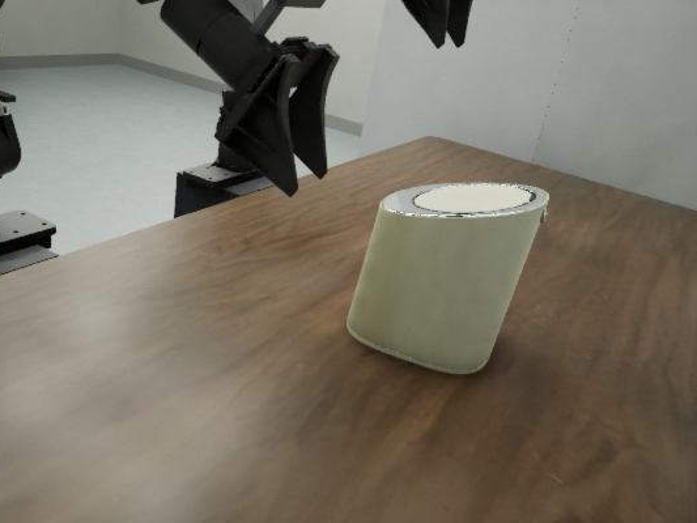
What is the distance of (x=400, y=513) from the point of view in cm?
42.1

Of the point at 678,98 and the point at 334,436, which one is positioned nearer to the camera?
the point at 334,436

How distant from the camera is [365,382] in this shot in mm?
547

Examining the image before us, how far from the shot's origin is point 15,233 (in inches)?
31.34

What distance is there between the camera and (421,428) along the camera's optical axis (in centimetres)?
50.4

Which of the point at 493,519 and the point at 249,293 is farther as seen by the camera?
the point at 249,293

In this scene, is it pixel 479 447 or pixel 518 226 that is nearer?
pixel 479 447

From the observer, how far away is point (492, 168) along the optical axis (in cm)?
127.9

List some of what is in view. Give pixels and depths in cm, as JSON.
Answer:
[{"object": "cream colored bin", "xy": [409, 285], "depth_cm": 56.4}]

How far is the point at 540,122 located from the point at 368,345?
35.68 inches

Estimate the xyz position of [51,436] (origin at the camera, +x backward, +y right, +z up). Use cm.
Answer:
(-42.9, -19.2, -11.3)

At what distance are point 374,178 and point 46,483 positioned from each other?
771 mm

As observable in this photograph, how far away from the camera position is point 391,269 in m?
0.570

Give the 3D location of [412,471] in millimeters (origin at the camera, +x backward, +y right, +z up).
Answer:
(-459, 44, -144)

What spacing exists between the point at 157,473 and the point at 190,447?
3.1 centimetres

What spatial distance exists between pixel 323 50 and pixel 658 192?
0.893 metres

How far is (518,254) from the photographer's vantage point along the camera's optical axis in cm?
55.1

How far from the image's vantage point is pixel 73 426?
0.441 metres
